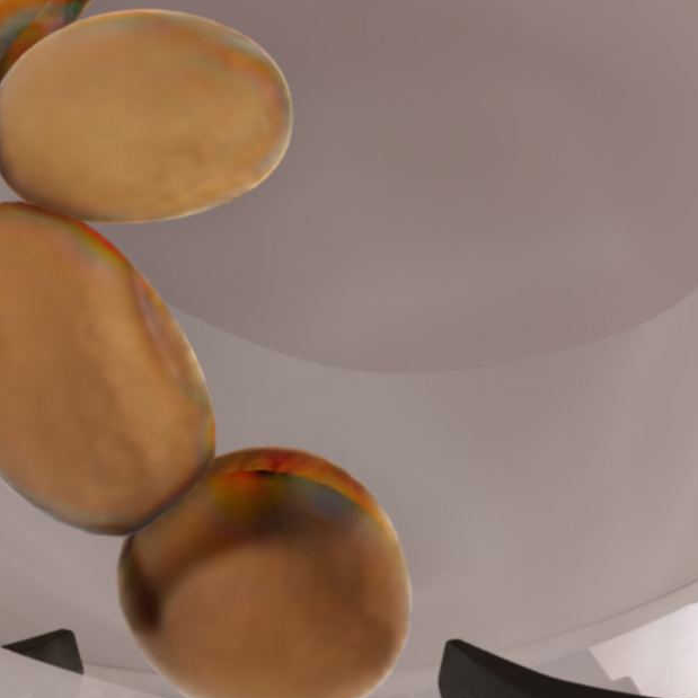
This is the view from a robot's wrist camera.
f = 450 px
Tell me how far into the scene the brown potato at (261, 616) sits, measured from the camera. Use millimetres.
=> Its depth is about 69 millimetres.
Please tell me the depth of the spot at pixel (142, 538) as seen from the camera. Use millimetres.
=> It's 78 millimetres away.
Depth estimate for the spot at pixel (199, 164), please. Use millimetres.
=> It's 67 millimetres away.
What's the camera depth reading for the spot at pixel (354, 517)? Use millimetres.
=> I'd estimate 86 millimetres.
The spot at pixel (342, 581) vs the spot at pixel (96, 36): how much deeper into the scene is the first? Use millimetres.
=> The spot at pixel (342, 581) is farther by 24 millimetres.
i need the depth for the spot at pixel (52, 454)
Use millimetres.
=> I'd estimate 64 millimetres.
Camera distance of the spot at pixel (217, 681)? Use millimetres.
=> The depth is 69 millimetres.
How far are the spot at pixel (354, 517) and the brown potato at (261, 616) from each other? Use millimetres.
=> That's roughly 27 millimetres.
